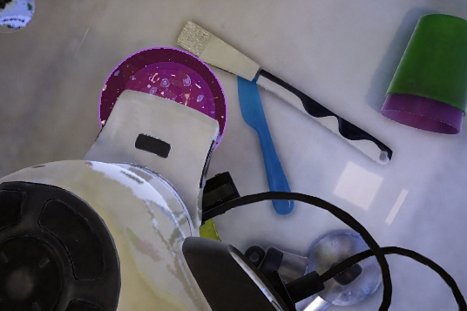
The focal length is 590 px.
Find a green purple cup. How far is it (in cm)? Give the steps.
Location: (402, 106)
Edges: (383, 103), (461, 123)
Apparent span = √((461 − 383)² + (123 − 103)²) = 81 px
Actual span ≈ 7.3 cm
Depth = focal length × actual span ÷ apparent span = 590 × 7.3 ÷ 81 = 53.2 cm
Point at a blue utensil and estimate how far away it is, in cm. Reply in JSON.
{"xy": [252, 116], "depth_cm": 60.3}
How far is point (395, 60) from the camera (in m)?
0.603
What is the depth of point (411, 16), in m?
0.599
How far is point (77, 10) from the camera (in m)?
0.579
